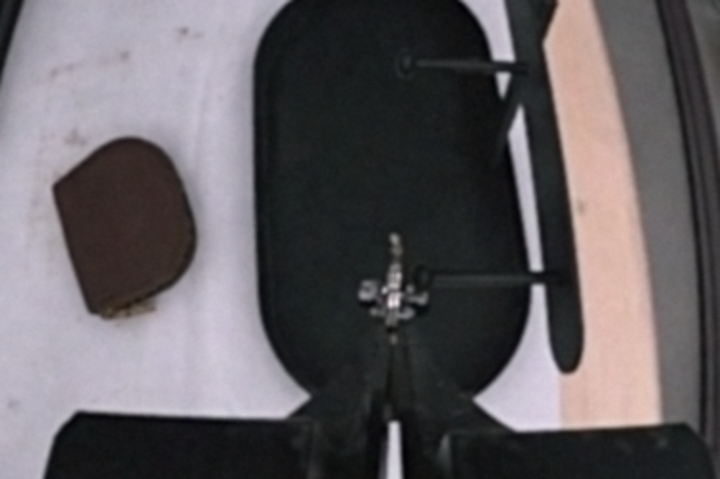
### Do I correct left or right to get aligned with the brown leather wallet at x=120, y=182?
left

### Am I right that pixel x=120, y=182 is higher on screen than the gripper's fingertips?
yes

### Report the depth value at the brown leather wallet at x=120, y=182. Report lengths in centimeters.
31.6

